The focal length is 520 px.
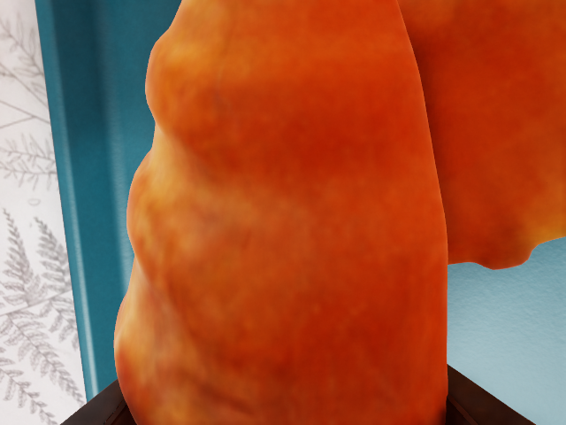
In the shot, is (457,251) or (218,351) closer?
(218,351)

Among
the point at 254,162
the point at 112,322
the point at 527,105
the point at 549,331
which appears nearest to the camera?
the point at 254,162

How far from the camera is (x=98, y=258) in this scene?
0.161 meters

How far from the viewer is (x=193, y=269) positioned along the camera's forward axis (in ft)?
0.210

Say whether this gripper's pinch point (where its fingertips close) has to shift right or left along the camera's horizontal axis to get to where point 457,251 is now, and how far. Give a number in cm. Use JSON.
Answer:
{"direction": "right", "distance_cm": 3.5}

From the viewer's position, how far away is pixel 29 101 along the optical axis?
166mm

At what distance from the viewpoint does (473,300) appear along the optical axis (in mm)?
140

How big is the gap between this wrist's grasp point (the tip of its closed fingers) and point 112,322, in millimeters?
89

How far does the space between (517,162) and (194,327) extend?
0.062 meters

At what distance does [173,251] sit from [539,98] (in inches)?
2.50

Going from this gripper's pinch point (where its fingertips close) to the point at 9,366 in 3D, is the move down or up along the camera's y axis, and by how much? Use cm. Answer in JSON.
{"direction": "down", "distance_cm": 2.6}

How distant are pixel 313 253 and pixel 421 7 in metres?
0.057

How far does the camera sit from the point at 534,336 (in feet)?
0.451

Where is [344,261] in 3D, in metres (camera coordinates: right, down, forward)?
(0.007, 0.006, 0.060)

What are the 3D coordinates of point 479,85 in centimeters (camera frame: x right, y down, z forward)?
(3.3, -2.1, 8.8)

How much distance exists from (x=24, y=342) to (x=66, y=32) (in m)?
0.116

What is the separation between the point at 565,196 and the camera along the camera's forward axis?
0.297 feet

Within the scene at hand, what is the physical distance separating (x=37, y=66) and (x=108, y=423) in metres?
0.127

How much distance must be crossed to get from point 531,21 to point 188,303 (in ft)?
0.224

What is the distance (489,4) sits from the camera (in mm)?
85

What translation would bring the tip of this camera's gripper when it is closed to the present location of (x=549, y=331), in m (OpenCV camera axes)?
(0.070, -0.002, 0.038)

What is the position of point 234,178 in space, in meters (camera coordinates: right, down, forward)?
(-0.006, -0.004, 0.062)

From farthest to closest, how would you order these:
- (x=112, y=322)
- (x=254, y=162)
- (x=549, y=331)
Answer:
(x=112, y=322), (x=549, y=331), (x=254, y=162)

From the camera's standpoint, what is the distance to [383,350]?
0.209ft

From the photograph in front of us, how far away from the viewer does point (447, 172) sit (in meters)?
0.095

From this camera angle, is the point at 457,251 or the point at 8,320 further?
the point at 8,320
